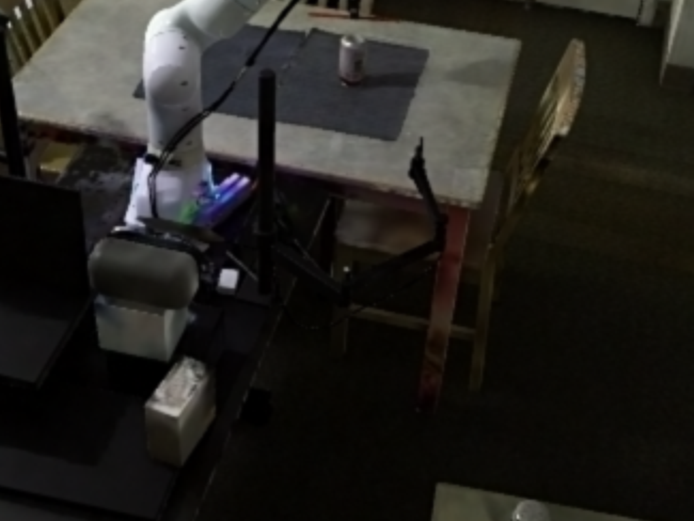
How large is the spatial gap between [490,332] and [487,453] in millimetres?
459

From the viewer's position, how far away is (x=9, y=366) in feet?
6.25

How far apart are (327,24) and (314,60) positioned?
7.89 inches

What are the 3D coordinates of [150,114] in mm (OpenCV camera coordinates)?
(-395, -294, 2260)

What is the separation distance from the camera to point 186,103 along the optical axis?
2191 mm

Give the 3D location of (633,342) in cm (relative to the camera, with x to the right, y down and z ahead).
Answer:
(82.9, 23.9, 330.7)

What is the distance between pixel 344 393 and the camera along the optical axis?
3.08m

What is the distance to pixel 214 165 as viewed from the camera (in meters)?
2.69

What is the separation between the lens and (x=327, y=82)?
9.414 ft

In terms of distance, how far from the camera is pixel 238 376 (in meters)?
2.11

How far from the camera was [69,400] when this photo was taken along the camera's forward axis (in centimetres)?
201.2

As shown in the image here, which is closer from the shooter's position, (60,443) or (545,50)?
(60,443)

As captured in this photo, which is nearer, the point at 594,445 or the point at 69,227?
the point at 69,227

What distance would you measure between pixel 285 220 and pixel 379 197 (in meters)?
0.27

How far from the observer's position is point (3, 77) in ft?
6.76

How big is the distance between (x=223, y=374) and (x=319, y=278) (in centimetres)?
26.0

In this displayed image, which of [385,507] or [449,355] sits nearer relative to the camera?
[385,507]
